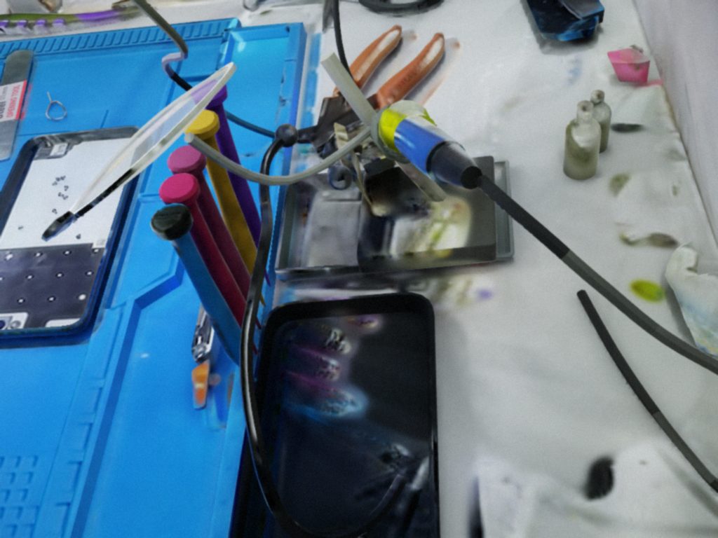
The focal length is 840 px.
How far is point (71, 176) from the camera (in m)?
0.496
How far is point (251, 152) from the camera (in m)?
0.494
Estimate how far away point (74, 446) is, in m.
0.371
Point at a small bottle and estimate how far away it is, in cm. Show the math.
Location: (585, 143)
Edges: (564, 138), (600, 142)
Span in pixels = sqrt((600 - 564)^2 + (142 - 138)^2) = 36 px
True span: about 1.8 cm
Distance = focal length * true span / span in pixels = 840 * 1.8 / 36 = 42.0 cm
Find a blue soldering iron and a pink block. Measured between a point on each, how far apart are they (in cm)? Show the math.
Blue soldering iron: pixel (407, 119), depth: about 33.4 cm
Pink block: pixel (627, 59), depth: about 48.3 cm
Difference across the image: about 14.8 cm
Depth difference = 48.3 - 33.4 = 14.9 cm
Distance = sqrt(difference across the image^2 + depth difference^2) = sqrt(14.8^2 + 14.9^2) = 21.0 cm
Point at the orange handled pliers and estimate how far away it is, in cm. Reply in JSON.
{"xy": [425, 57], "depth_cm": 51.7}
